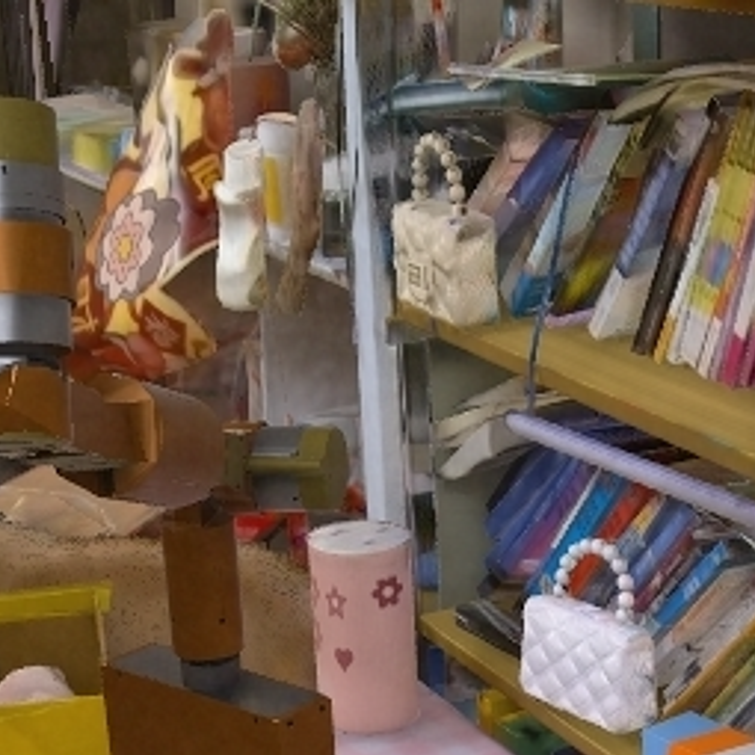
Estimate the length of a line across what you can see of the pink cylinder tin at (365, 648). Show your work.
Actual span ≈ 13.5 cm
Edges: (361, 577), (370, 734)
Apparent span = √((370 - 361)² + (734 - 577)²) = 157 px
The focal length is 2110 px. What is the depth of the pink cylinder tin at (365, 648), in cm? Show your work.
Distance from the camera = focal length × actual span / apparent span = 2110 × 13.5 / 157 = 181.4 cm
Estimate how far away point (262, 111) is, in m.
2.491
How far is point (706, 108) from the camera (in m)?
1.456
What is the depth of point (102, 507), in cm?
219.2
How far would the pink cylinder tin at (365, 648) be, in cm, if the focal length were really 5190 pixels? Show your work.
Distance from the camera = focal length × actual span / apparent span = 5190 × 13.5 / 157 = 446.3 cm
